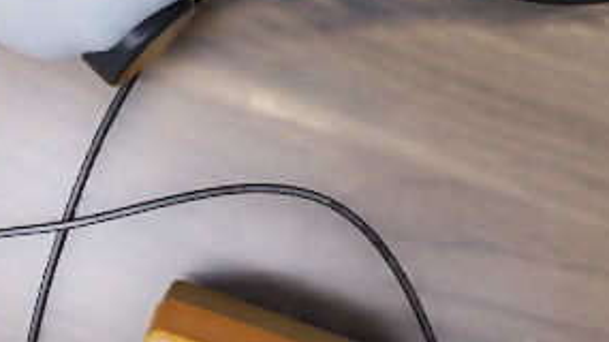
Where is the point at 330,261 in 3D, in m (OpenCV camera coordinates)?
(0.007, 0.025, 0.238)

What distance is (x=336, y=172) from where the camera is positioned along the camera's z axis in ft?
0.78

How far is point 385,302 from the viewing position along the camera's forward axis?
23.9cm

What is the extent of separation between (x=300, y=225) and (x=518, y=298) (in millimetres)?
63

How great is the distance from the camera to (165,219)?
234mm

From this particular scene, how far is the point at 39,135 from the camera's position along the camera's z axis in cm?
23.1

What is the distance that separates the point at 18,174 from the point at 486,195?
125mm

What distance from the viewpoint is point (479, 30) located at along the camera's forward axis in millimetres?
238

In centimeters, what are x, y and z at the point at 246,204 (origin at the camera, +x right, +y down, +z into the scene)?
(-1.6, 0.9, 23.6)

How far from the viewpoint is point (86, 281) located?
23.4 centimetres

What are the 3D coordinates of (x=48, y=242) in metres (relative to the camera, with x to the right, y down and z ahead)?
(-0.068, 0.019, 0.232)

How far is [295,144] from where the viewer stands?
0.24 metres

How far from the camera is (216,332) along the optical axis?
7.26 inches

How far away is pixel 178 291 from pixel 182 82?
5.6 centimetres

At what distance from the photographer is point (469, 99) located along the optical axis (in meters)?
0.24
